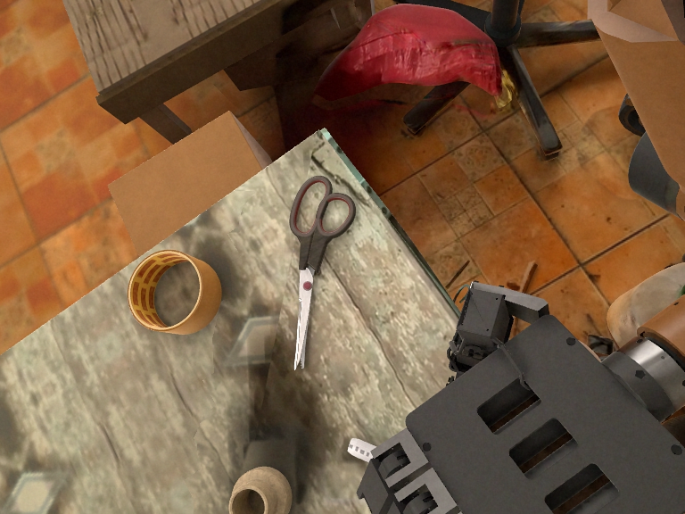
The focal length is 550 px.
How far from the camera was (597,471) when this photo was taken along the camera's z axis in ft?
1.007

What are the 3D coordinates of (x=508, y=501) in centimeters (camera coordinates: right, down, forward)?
(9.3, 13.7, 30.7)

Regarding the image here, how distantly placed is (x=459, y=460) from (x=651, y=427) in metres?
0.106

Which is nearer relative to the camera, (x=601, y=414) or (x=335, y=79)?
(x=601, y=414)

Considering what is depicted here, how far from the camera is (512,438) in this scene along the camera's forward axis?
322 millimetres

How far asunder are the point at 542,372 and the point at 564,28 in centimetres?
116.3

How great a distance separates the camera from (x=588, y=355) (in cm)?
32.9

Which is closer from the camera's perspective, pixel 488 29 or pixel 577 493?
pixel 577 493

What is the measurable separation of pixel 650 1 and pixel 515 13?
105.6 cm

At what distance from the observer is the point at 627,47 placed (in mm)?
243

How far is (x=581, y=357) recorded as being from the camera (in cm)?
33.0

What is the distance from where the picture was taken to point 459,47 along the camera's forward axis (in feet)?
3.779

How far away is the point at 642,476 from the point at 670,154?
0.574ft

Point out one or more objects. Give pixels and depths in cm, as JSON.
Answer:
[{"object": "tape roll", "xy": [209, 303], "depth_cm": 55.4}, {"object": "red bag", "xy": [470, 56], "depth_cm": 114.4}]

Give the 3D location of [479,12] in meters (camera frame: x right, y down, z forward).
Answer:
(0.323, -0.577, 1.290)

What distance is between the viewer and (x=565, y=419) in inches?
12.47

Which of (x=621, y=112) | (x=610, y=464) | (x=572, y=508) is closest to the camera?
(x=610, y=464)

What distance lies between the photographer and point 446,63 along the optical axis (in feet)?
3.840
